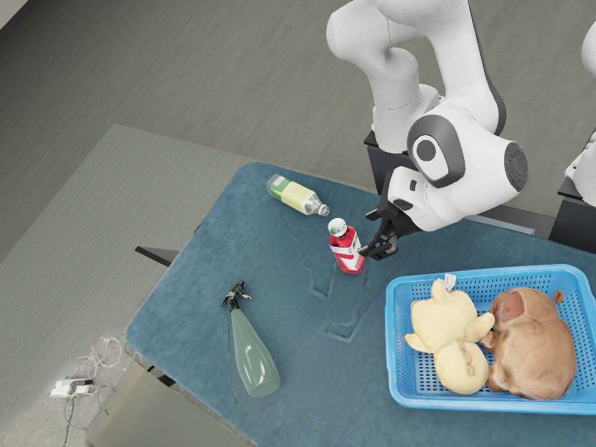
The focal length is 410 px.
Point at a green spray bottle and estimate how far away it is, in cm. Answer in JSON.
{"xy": [249, 365], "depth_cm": 91.5}
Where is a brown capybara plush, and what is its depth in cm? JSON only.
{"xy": [533, 329], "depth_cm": 72.5}
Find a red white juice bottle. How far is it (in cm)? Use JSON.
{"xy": [341, 252], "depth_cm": 92.8}
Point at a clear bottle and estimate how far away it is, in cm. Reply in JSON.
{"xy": [299, 192], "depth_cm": 112.4}
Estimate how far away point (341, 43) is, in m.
0.879
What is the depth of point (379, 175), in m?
1.263
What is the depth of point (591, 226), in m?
0.926
